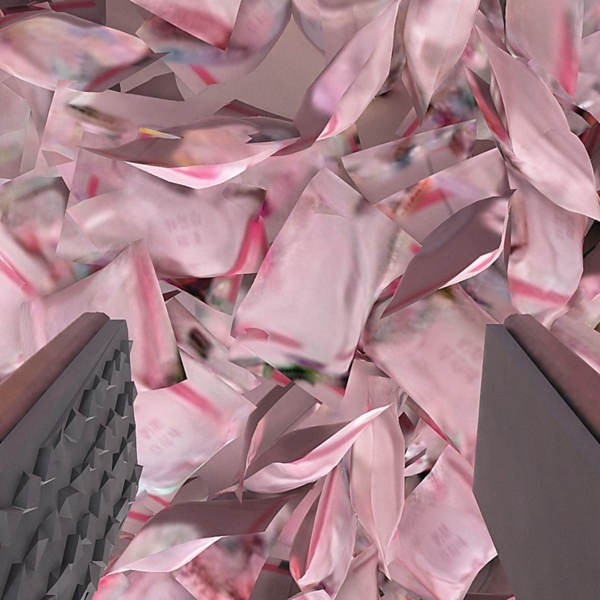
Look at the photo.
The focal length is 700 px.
**Guess how far pixel (401,419) is from the lens.**
25.5 cm, roughly.

**Which is the more faraway one, pixel (79,451) or pixel (94,249)?**
Pixel (94,249) sits farther back.

**What's the camera's distance to pixel (332,269)?**
Roughly 20.4 cm from the viewpoint.

**Pixel (459,521) is how far from the camera?**
Depth: 24.0 cm.

**how far between pixel (310,576) and pixel (79,451)**
Straight line: 16.2 cm.

**From where this photo was taken, how far away is pixel (310,576)?**
Its depth is about 21.4 cm.

**Tell me the distance from the camera to pixel (231,116).**
Pixel (231,116) sits about 21.1 cm away.

